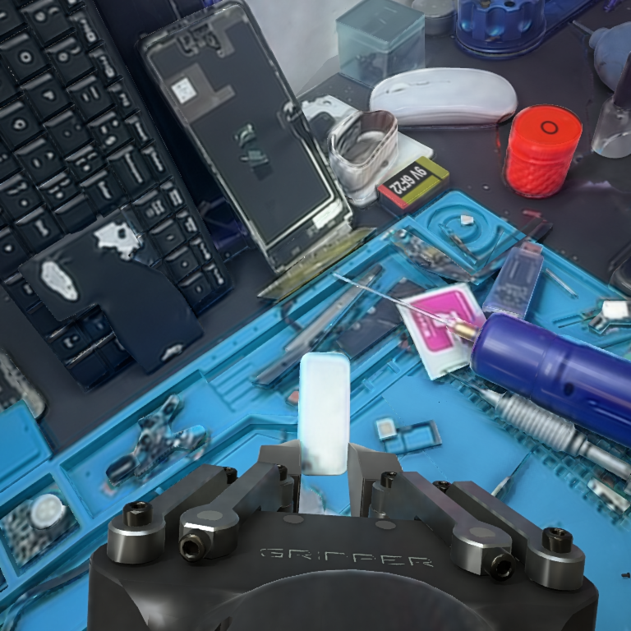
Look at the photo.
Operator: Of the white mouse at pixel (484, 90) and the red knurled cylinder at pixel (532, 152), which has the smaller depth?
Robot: In this photo, of the white mouse at pixel (484, 90) and the red knurled cylinder at pixel (532, 152), the one closer to the camera is the red knurled cylinder.
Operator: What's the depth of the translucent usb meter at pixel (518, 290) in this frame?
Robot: From the lens, the translucent usb meter at pixel (518, 290) is about 0.364 metres away.
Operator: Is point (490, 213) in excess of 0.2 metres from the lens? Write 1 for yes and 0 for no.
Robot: 1
